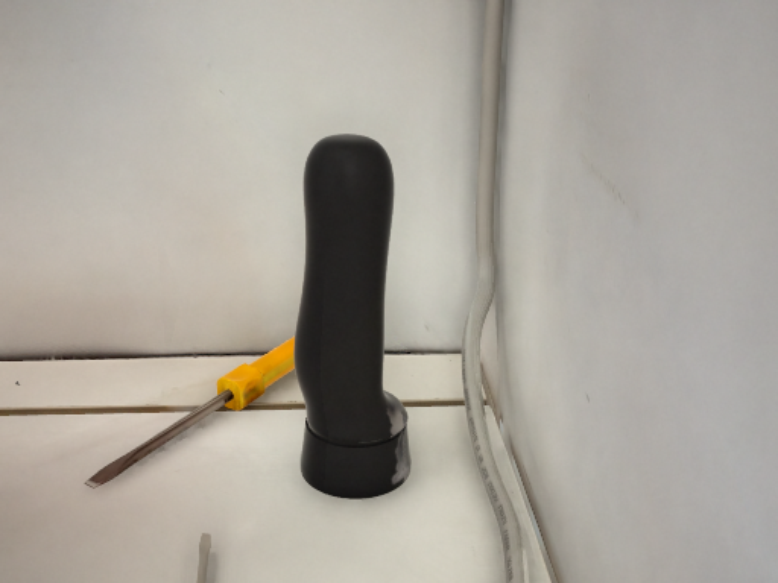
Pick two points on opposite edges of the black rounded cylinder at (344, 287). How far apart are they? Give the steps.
Actual size ≈ 14.4 cm
Endpoints: (335, 135), (358, 499)
Apparent size = √((358 - 335)² + (499 - 135)²) = 365 px
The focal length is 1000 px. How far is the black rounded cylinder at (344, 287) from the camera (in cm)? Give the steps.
Depth = focal length × actual size / apparent size = 1000 × 14.4 / 365 = 39.5 cm
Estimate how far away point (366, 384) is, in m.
0.380
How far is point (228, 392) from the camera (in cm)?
45.9
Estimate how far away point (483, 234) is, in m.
0.466
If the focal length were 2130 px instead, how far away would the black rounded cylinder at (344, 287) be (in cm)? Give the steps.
Depth = focal length × actual size / apparent size = 2130 × 14.4 / 365 = 84.0 cm
